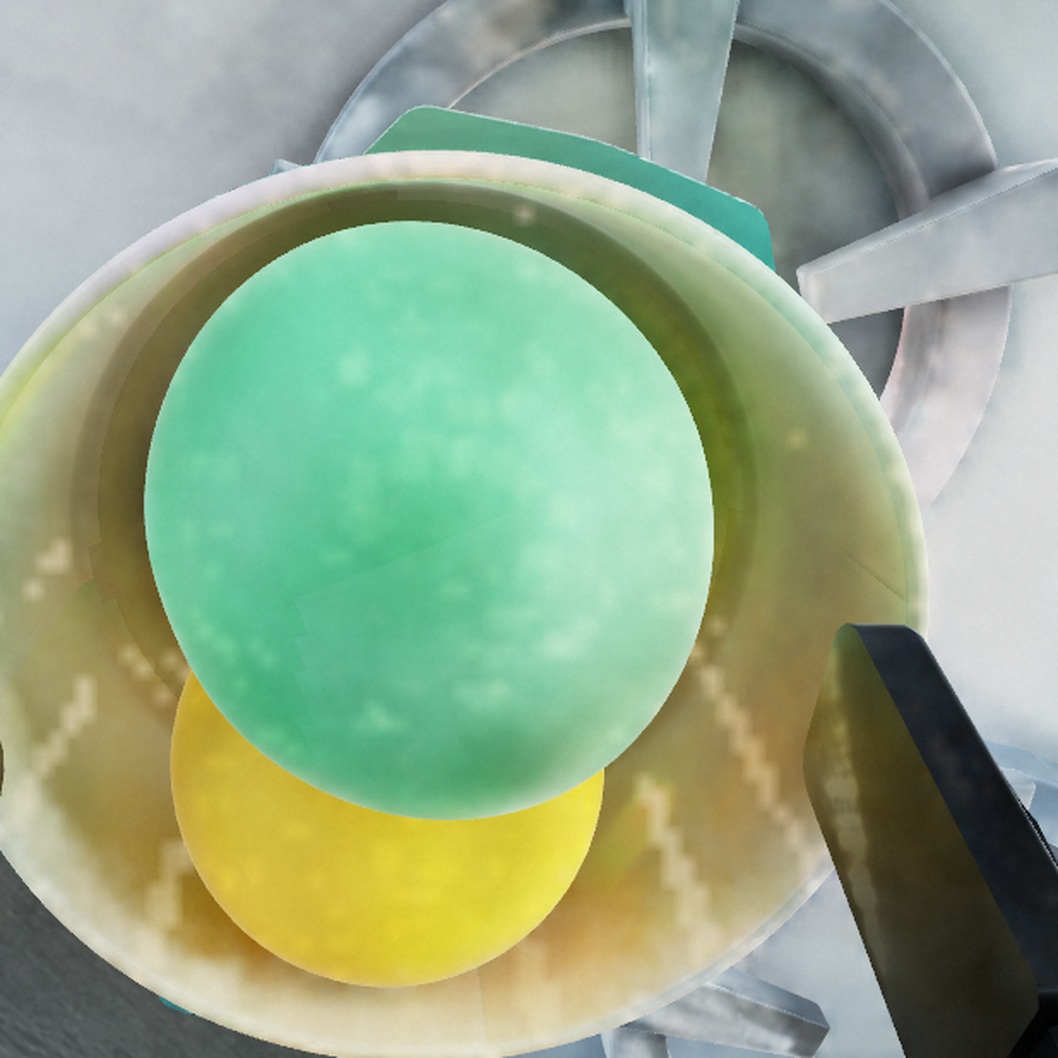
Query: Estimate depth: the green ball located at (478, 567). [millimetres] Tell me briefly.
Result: Looking through the camera, the green ball located at (478, 567) is about 93 mm away.
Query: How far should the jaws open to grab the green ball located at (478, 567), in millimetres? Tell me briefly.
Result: The green ball located at (478, 567) is approximately 56 mm in width.
